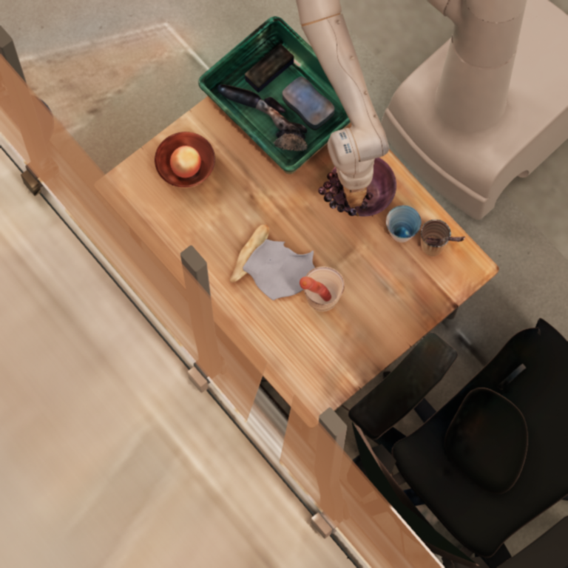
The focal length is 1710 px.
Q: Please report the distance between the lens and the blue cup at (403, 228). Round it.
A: ~4.0 m.
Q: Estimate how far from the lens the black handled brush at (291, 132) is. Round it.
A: ~4.1 m.
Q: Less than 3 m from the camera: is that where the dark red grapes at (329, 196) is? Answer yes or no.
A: No.
